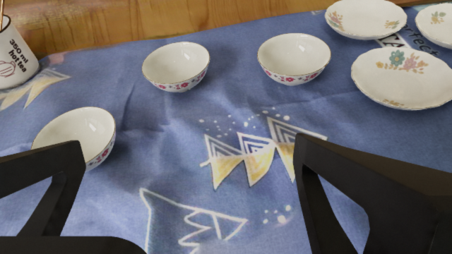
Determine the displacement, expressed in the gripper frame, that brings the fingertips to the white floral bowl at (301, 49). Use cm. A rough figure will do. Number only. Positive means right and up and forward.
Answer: 12, -3, 30
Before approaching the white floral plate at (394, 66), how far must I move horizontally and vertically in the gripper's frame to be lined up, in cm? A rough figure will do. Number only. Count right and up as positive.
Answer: 23, -4
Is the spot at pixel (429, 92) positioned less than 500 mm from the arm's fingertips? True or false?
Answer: true
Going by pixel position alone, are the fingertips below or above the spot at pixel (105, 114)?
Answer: below
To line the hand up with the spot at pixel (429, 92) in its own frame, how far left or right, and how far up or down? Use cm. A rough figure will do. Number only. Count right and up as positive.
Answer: 25, -6
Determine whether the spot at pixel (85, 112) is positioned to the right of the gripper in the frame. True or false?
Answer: false
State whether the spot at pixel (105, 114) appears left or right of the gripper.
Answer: left
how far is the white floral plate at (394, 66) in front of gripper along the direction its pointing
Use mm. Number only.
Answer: 271
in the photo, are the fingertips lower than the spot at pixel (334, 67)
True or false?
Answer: true
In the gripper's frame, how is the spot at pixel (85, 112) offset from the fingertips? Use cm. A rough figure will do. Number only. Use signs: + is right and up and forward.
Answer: -15, -8, 21
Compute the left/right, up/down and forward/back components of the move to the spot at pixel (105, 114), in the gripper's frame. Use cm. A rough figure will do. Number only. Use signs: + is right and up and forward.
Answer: -12, -8, 21
